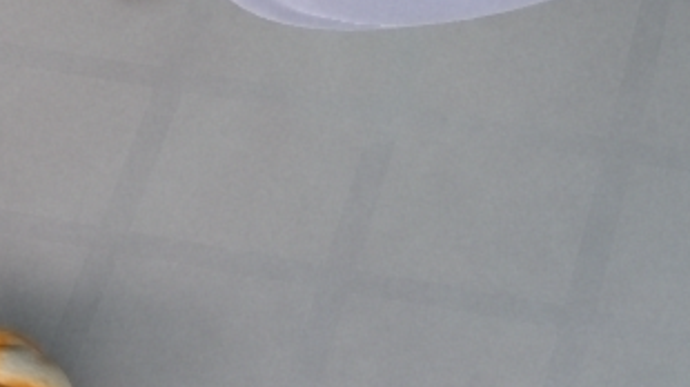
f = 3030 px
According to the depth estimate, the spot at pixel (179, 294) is 1.092 meters from the camera.
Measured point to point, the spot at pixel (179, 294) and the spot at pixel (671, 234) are 0.181 meters apart.
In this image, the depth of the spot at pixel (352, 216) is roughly 1.117 meters.
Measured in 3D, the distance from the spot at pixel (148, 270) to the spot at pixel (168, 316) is 0.024 meters.
